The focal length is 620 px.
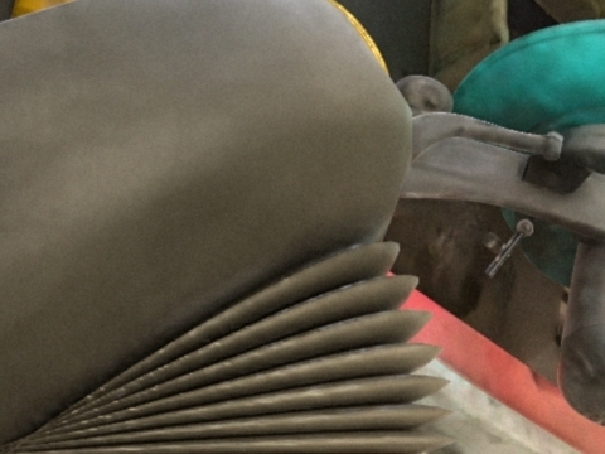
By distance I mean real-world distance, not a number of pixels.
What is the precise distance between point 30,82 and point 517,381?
0.54 metres

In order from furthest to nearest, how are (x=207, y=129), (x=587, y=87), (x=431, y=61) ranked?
(x=431, y=61)
(x=587, y=87)
(x=207, y=129)

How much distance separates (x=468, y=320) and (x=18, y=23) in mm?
679

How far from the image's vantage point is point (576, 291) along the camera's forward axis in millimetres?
516

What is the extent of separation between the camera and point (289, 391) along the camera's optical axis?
0.09 meters

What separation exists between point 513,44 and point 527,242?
0.701 ft

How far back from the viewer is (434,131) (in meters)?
0.50

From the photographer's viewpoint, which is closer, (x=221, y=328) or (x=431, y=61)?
(x=221, y=328)

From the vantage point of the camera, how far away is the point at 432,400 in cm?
48.5

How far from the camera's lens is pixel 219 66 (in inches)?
3.09

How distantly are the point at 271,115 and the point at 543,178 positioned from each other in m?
0.47

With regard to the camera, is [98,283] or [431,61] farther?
[431,61]

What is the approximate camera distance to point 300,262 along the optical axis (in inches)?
3.76

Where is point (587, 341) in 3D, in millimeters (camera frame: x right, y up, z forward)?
(224, -91, 470)

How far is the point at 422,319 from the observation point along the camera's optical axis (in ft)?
0.36

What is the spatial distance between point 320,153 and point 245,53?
0.055 feet

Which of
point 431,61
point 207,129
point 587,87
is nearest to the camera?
point 207,129

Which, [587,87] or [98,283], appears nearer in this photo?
[98,283]

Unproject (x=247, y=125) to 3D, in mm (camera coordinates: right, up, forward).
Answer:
(-6, 13, 78)

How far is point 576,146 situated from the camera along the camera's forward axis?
1.635 ft

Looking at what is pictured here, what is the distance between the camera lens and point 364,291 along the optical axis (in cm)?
9.6

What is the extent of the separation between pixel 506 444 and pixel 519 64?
0.34m

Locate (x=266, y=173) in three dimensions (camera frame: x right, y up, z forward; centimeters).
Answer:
(-0.4, 0.7, 8.1)
